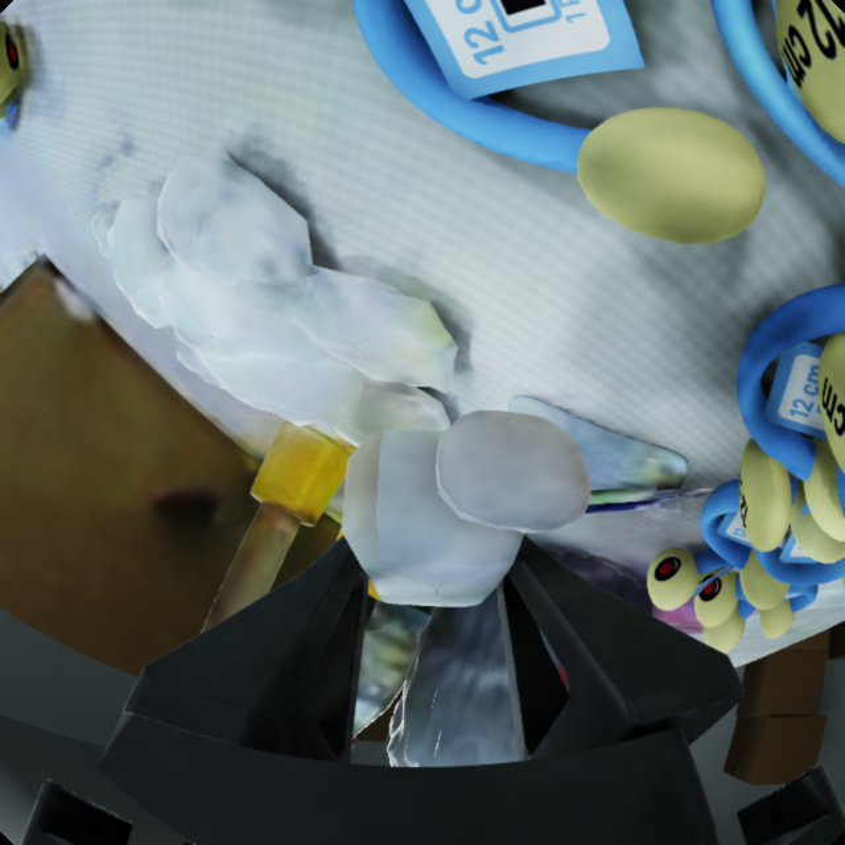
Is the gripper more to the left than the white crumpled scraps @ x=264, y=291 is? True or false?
false

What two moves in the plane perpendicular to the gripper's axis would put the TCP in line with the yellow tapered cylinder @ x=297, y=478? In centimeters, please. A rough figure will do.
9cm left, 8cm down

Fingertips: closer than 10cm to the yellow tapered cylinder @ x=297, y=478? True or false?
false

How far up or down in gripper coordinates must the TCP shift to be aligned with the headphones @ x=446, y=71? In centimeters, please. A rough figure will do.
12cm up

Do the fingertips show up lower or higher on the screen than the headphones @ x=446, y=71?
lower

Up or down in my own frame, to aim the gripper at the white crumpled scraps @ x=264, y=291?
up

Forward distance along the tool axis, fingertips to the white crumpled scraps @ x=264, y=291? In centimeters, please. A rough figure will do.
6cm

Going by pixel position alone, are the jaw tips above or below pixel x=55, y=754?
above

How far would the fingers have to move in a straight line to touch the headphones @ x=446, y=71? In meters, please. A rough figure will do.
0.12m

